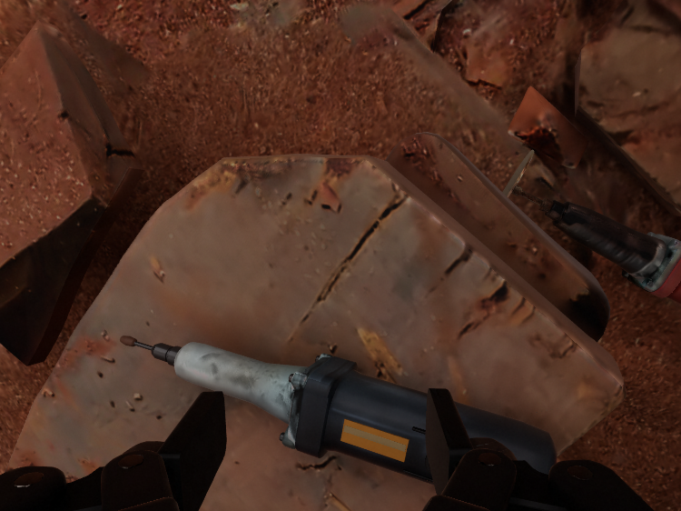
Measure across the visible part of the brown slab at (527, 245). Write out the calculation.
True span ~ 22.7 cm
Endpoints: (403, 139), (610, 317)
Span in the image = sqrt((610 - 403)**2 + (317 - 139)**2) = 273 px
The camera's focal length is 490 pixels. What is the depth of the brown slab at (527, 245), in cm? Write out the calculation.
Depth = focal length * true span / span in the image = 490 * 22.7 / 273 = 40.7 cm
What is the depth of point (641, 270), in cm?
51.2
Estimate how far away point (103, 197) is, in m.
0.570
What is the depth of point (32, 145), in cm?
60.4
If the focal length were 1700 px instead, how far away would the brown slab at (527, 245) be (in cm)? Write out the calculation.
Depth = focal length * true span / span in the image = 1700 * 22.7 / 273 = 141.4 cm
